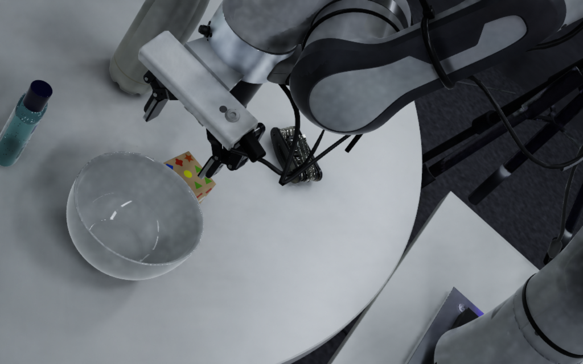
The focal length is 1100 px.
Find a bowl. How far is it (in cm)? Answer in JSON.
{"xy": [152, 222], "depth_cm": 126.8}
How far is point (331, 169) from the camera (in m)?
1.523
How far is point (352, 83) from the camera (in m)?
0.989
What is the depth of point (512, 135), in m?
1.012
